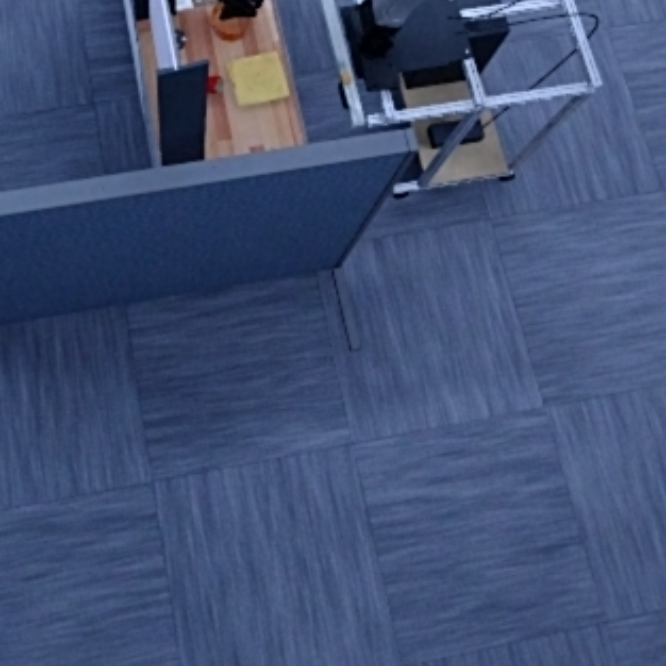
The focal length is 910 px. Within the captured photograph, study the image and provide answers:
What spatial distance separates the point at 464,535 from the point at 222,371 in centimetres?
70.3

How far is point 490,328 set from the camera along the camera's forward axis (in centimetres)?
243.3

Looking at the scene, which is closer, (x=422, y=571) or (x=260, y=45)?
(x=260, y=45)

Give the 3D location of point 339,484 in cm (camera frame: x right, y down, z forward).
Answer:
(1.0, 36.2, 229.7)

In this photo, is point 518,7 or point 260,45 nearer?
point 260,45

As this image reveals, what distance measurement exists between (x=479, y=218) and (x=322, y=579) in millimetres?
1012

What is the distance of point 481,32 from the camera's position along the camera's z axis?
2202 millimetres

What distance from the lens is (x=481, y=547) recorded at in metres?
2.326

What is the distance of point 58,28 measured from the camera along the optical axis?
239.4cm

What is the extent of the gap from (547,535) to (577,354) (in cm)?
45.7

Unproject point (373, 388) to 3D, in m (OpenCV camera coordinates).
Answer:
(0.097, 0.135, 2.354)

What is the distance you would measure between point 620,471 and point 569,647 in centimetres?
43.5

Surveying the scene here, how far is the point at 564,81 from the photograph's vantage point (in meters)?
2.606

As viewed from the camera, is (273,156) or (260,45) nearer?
(273,156)

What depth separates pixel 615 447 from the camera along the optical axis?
2.427 m

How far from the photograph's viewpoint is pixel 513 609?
2312 millimetres

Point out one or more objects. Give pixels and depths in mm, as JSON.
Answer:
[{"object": "yellow napkin", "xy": [267, 79], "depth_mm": 1812}]

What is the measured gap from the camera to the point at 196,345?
2299 millimetres
